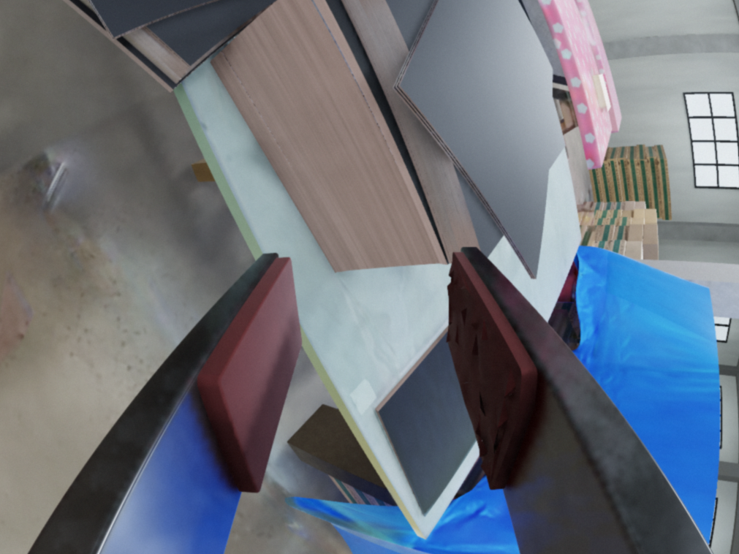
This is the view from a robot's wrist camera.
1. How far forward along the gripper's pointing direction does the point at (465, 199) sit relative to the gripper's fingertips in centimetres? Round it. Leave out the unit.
20
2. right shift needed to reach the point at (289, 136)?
no
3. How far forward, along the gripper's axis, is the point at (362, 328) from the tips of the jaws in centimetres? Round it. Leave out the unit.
31
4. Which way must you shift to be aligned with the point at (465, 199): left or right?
right
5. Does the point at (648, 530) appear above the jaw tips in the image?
no
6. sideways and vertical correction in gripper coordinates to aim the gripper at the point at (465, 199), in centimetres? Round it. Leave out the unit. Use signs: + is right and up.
[7, -1]
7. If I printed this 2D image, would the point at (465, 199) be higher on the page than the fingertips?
yes
